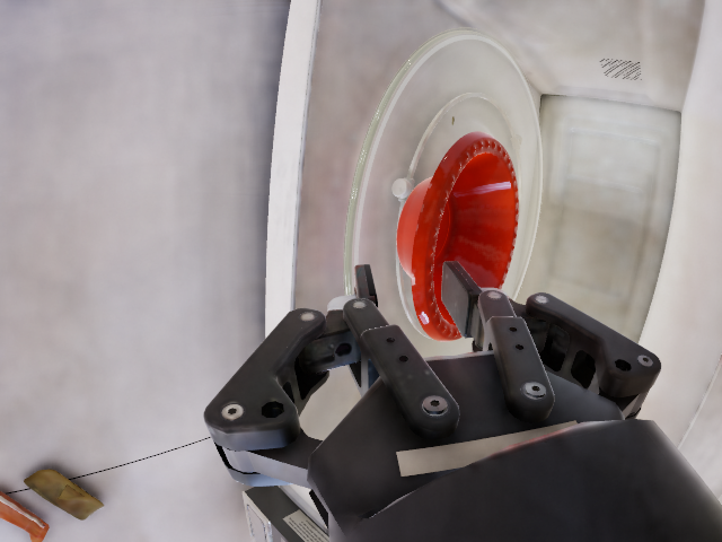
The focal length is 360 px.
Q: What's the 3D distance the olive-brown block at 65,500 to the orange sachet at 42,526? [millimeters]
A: Approx. 37 mm
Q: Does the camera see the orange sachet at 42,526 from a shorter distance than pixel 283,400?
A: No
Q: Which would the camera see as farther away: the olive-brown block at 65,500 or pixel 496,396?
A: The olive-brown block at 65,500
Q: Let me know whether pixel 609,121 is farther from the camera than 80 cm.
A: No
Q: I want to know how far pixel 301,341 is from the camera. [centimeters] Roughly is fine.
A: Approx. 11 cm
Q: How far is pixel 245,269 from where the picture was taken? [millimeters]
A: Approx. 257 mm
